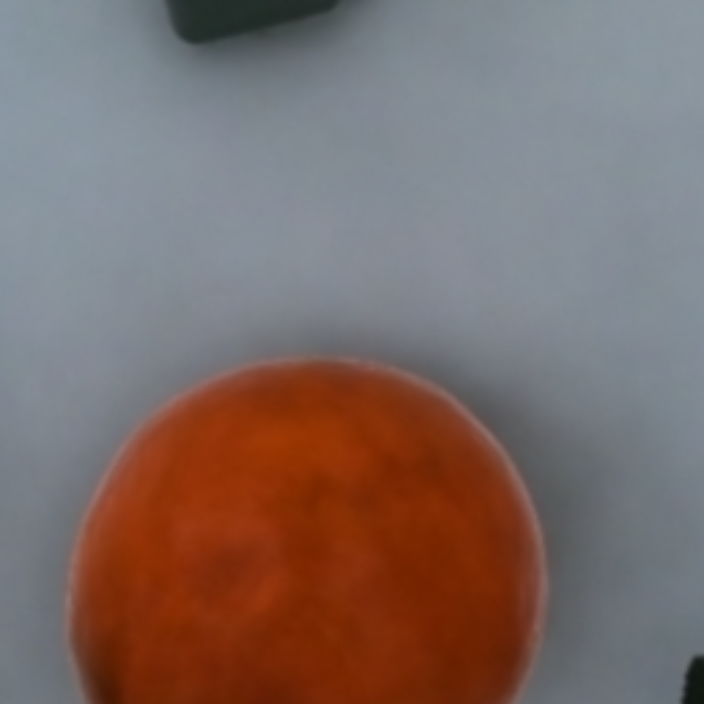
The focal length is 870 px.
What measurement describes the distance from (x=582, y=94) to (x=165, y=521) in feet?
0.387

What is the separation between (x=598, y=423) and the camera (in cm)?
17.1

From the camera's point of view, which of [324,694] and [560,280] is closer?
[324,694]

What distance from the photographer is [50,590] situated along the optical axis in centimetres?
16.1

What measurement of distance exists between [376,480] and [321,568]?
13 mm

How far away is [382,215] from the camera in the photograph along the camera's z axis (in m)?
0.171

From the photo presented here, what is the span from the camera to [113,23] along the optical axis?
0.560ft

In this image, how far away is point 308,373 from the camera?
12.3 cm

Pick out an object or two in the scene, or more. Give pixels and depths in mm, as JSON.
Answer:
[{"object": "orange red persimmon", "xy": [360, 606], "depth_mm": 107}]

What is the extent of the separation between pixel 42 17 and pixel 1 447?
0.265ft

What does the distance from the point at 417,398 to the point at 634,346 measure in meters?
0.068

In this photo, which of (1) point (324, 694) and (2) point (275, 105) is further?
(2) point (275, 105)

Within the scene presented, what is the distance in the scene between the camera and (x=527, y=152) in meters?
0.174

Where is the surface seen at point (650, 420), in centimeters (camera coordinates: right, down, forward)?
(5.8, 1.4, 17.2)

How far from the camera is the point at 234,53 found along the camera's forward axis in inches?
6.77

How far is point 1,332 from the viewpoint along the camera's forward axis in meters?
0.165

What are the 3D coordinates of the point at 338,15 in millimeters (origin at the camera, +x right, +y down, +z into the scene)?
(-3, -62, 174)
